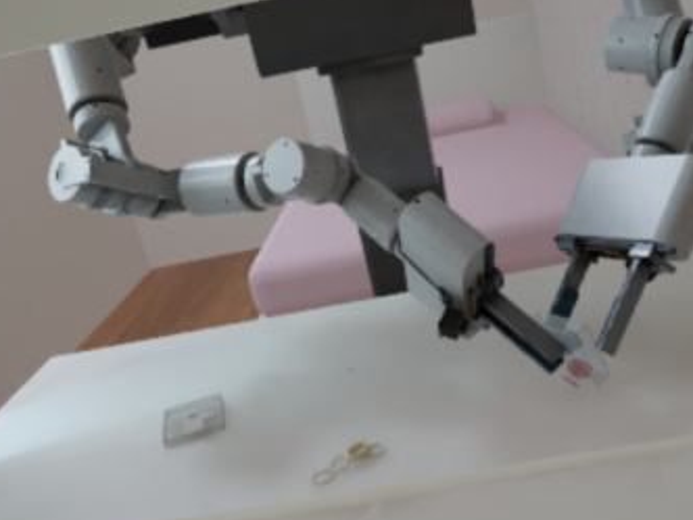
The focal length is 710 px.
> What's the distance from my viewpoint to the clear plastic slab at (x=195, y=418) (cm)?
From the lens, the clear plastic slab at (x=195, y=418) is about 79.6 cm away.
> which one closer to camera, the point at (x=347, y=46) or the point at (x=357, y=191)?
For the point at (x=347, y=46) versus the point at (x=357, y=191), closer to the camera is the point at (x=357, y=191).
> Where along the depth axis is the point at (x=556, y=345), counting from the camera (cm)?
The photo places the point at (x=556, y=345) at a depth of 65.1 cm.
